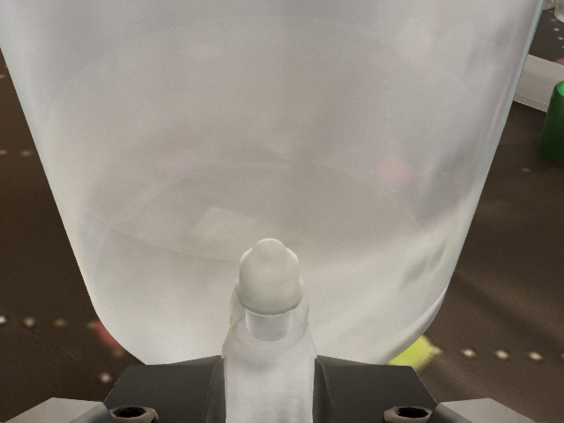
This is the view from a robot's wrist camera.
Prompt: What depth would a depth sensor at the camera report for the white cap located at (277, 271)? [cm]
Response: It's 11.3 cm away.

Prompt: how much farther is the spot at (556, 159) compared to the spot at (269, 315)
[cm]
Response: by 13.3 cm

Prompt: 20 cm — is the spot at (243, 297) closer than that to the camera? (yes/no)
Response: Yes

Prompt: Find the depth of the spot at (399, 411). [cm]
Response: Roughly 7.6 cm from the viewpoint.

